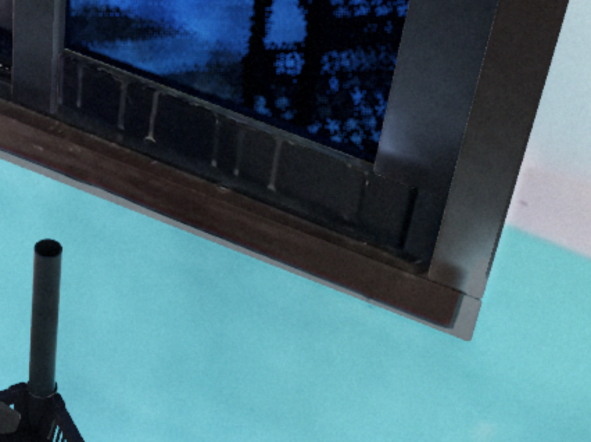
camera range to the surface at (364, 42)	1.21 meters
farther of the surface at (502, 46) and the surface at (332, 251)	the surface at (332, 251)
the surface at (430, 168) depth (from camera)	1.24 meters
camera-to-surface at (54, 423) distance	1.16 meters
sensor-to-surface at (56, 108) distance	1.35 meters
the surface at (393, 4) depth	1.18 meters
